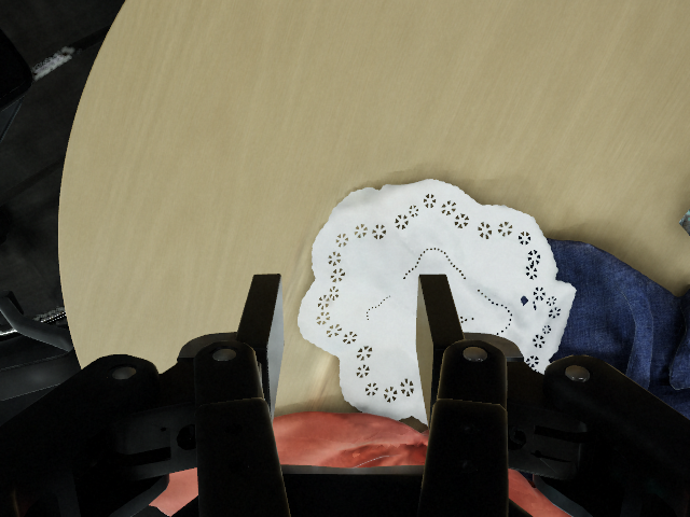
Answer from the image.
I want the one farther from the camera, the spot at pixel (198, 35) or the spot at pixel (58, 509). -> the spot at pixel (198, 35)
I want the one farther from the camera, the spot at pixel (217, 462) or the white scalloped paper placemat near (394, 334). -> the white scalloped paper placemat near (394, 334)
distance from camera to the spot at pixel (77, 152)? Give it in inches. -> 24 in
Depth of the spot at pixel (174, 182) from the viewer? Give it in inches. -> 24 in
Any idea how far the spot at pixel (198, 35) is from the white scalloped paper placemat near (394, 334)? Give it in inches. -> 11 in
